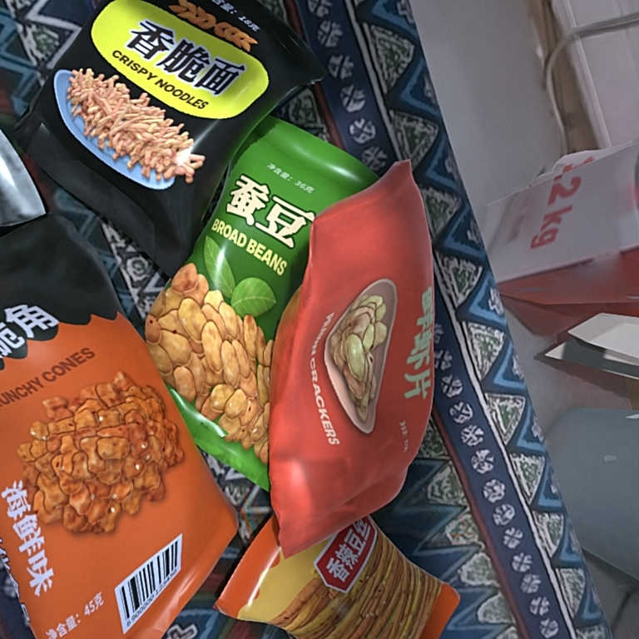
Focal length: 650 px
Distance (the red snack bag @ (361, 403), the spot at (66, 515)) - 0.119 m.
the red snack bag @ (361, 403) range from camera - 0.269 m.
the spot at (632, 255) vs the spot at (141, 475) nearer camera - The spot at (141, 475).
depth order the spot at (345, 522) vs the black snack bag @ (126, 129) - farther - The spot at (345, 522).
